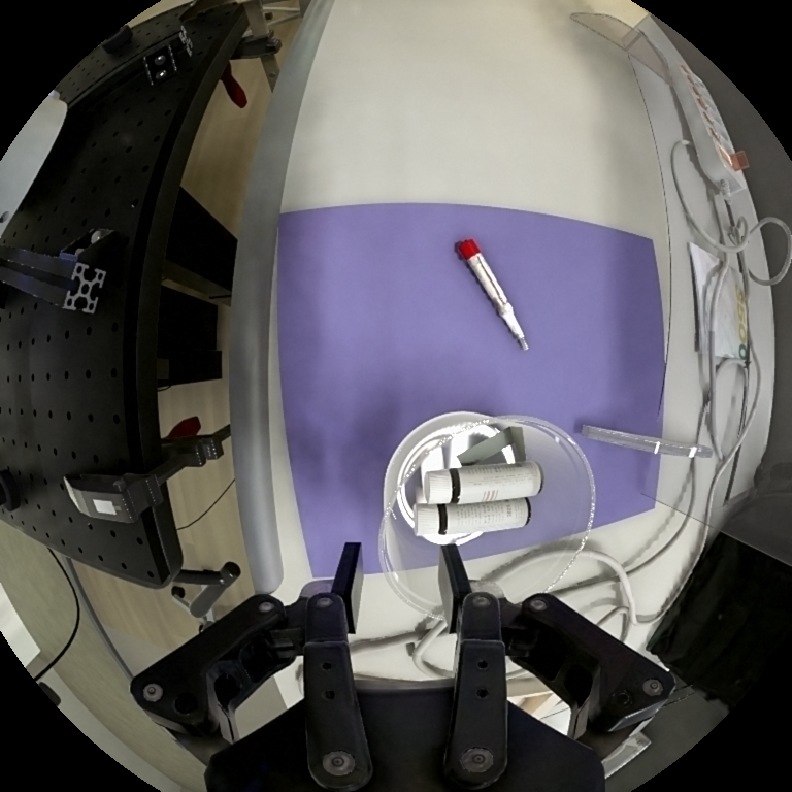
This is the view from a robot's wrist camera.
Point [249, 205] lies roughly 24.4 centimetres from the fingertips.
In this image, the small bottle at [494, 510] sits on the gripper's right.
In this image, the paper slip at [499, 439] sits on the gripper's right.
